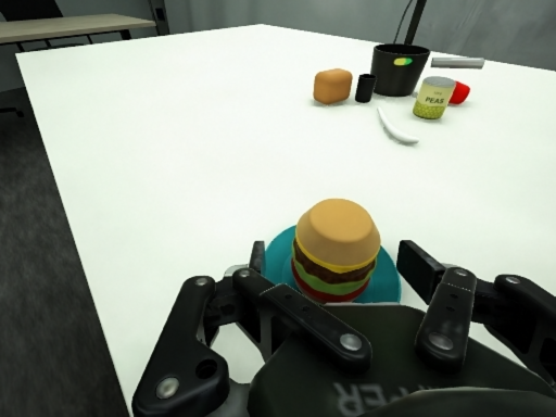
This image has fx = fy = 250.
Prompt: Quick one: depth of the white curved rod at x=405, y=137? Answer in cm. Round it. Just the number.
Response: 32

Prompt: How do the can at x=436, y=87 and the point at x=357, y=186 compare, which is closer to the camera?
Response: point at x=357, y=186

Prompt: Let me know the depth of the point at x=36, y=285. Answer in cm. Round it. Just the number.
Response: 107

Prompt: How far is the toy burger at x=336, y=274 from where the picture was taken? Answer in cm. Round it. Just the number.
Response: 14

Prompt: The black pot at x=397, y=64 — depth? Answer in cm. Round it. Just the number.
Response: 42

